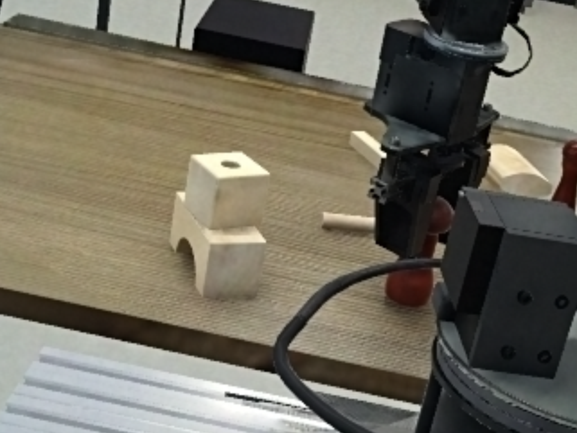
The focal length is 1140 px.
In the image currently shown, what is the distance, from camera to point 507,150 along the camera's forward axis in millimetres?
742

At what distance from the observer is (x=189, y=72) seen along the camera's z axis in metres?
0.882

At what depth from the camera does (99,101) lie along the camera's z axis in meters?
0.787

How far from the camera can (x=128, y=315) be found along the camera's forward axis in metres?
0.527

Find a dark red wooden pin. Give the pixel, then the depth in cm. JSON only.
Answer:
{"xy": [565, 193], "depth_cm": 65.2}

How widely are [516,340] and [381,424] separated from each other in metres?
0.133

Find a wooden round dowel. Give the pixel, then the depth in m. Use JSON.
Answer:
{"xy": [340, 223], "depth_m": 0.651}

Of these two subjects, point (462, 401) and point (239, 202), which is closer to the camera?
point (462, 401)

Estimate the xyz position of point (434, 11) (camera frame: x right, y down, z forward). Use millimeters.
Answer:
(67, -95, 526)

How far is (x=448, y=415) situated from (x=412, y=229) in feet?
0.594

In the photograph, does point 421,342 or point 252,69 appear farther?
point 252,69

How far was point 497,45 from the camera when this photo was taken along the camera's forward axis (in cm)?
52.3

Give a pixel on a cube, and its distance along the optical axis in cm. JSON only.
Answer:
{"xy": [221, 184], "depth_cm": 54.5}

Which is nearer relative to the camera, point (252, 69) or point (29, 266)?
point (29, 266)

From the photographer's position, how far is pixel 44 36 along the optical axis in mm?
903

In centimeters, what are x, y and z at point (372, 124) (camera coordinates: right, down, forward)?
(6.3, -6.8, 84.1)

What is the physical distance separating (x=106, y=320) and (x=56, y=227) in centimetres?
8.9

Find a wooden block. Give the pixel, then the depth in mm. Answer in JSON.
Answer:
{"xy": [241, 257], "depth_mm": 552}

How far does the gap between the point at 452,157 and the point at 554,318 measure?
20.1cm

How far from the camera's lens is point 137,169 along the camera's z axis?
2.256ft

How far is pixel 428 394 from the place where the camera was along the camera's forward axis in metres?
0.384
